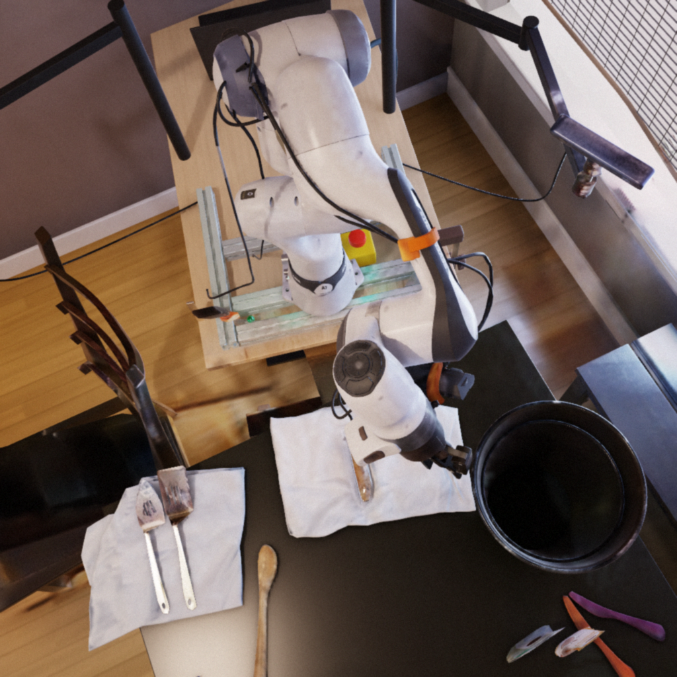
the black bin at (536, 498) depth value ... 1.36 m
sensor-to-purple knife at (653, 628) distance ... 1.25 m
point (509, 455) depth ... 1.31 m
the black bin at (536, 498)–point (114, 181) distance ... 1.76 m
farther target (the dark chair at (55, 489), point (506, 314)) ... Point (506, 314)
